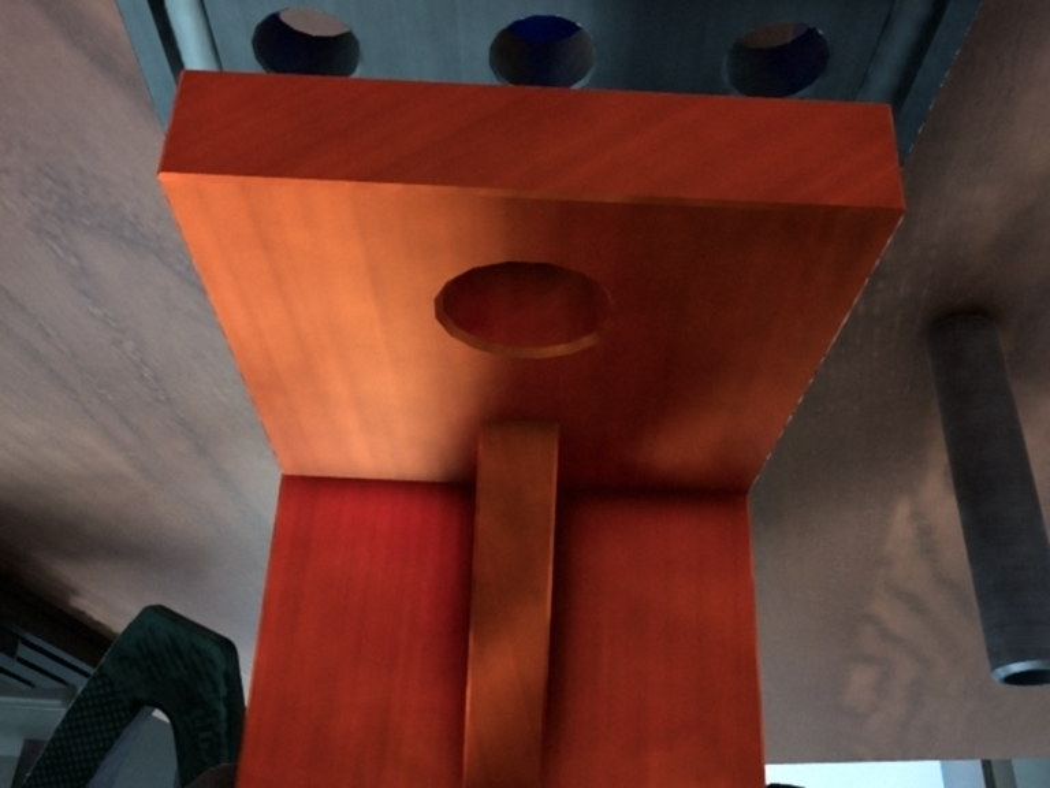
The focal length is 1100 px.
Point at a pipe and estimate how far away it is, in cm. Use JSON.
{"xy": [983, 509], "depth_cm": 28.2}
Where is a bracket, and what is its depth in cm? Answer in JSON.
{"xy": [536, 506], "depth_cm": 8.3}
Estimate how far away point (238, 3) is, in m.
0.107
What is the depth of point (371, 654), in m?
0.087
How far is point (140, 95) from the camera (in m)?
0.240
